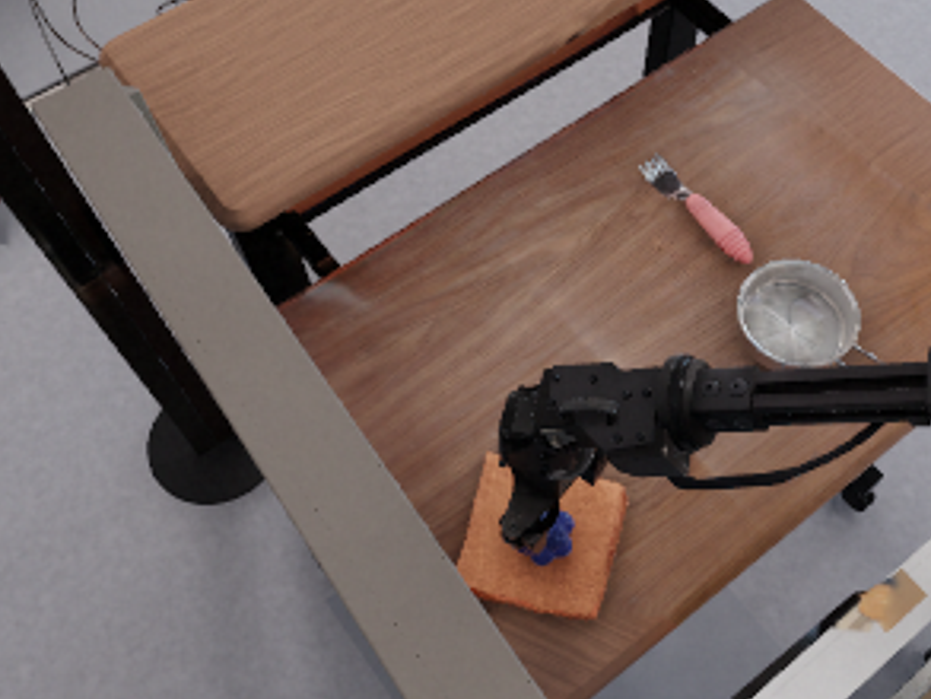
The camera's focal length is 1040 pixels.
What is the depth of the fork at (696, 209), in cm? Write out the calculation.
Actual size ≈ 13.5 cm
Edge pixels: (645, 162), (752, 260)
Size in the image = √((752 − 645)² + (260 − 162)²) = 145 px
Depth = focal length × actual size / size in the image = 1040 × 13.5 / 145 = 96.8 cm
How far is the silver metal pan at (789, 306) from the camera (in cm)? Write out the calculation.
Actual size ≈ 9.7 cm
Edge pixels: (737, 318), (857, 311)
Size in the image = √((857 − 737)² + (318 − 311)²) = 120 px
Depth = focal length × actual size / size in the image = 1040 × 9.7 / 120 = 84.1 cm
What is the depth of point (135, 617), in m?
1.350
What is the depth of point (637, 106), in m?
0.978
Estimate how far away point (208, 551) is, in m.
1.395
